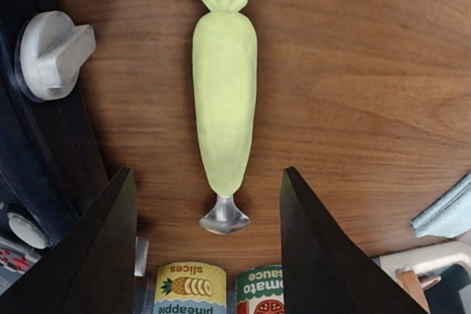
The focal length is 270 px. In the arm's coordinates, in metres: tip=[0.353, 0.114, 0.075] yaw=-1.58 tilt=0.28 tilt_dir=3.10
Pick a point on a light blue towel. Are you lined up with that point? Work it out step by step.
Light blue towel: at (453, 207)
Where the gripper would land: (209, 121)
Gap right in the picture ≈ 0.195 m
Gap up in the picture ≈ -0.086 m
Picture right, in the arm's axes = (cos(yaw), sin(yaw)) = (cos(-1.58), sin(-1.58)) = (-0.009, -1.000)
Picture up, in the arm's axes = (-sin(yaw), cos(yaw)) = (1.000, -0.009)
Move = gap right × picture right + gap up × picture up = 0.195 × (-0.009, -1.000) + (-0.086) × (1.000, -0.009) = (-0.088, -0.194) m
New position = tip + move = (0.353, 0.114) + (-0.088, -0.194) = (0.265, -0.080) m
Distance to move = √((-0.088)² + (-0.194)²) = 0.213 m
Lined up (within 0.02 m)? 0.213 ≥ 0.02, so no
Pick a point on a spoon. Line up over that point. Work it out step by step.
Spoon: at (225, 98)
Where the gripper would land: (209, 121)
Gap right in the picture ≈ 0.005 m
Gap up in the picture ≈ 0.010 m
Picture right, in the arm's axes = (cos(yaw), sin(yaw)) = (cos(-1.58), sin(-1.58)) = (-0.009, -1.000)
Picture up, in the arm's axes = (-sin(yaw), cos(yaw)) = (1.000, -0.009)
Move = gap right × picture right + gap up × picture up = 0.005 × (-0.009, -1.000) + 0.010 × (1.000, -0.009) = (0.010, -0.005) m
New position = tip + move = (0.353, 0.114) + (0.010, -0.005) = (0.363, 0.109) m
Distance to move = √(0.010² + (-0.005)²) = 0.011 m
Lined up before the move (within 0.02 m)? 0.011 < 0.02, so yes
